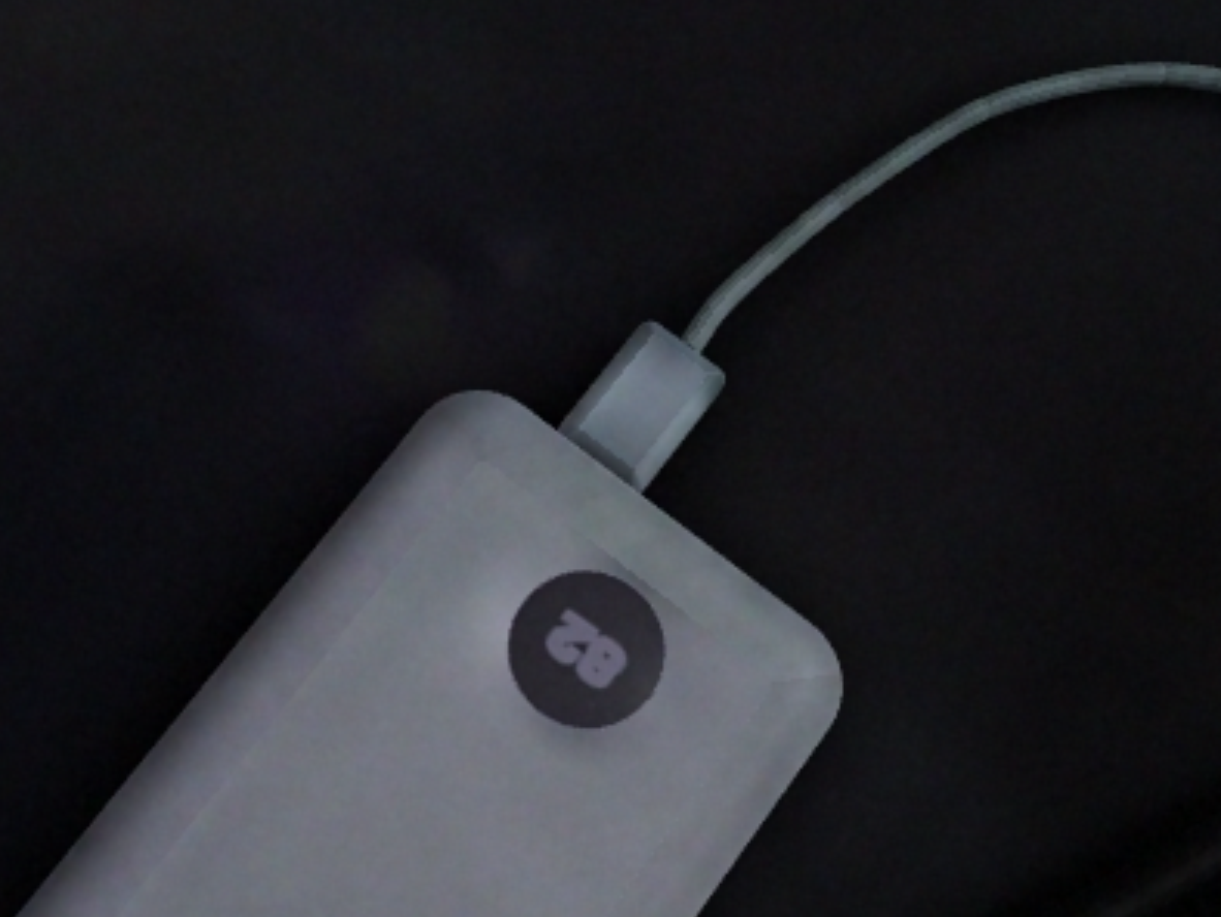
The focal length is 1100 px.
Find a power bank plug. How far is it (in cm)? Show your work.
Location: (643, 401)
Edge pixels: (602, 371), (684, 436)
Apparent span = sqrt((684 - 602)**2 + (436 - 371)**2) = 105 px
Physical span ~ 1.4 cm
Distance from the camera = focal length * physical span / apparent span = 1100 * 1.4 / 105 = 14.7 cm
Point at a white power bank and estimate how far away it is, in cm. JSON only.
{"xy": [407, 859], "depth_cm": 12.8}
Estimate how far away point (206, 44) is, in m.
0.174
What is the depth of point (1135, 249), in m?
0.177
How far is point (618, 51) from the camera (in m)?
0.177
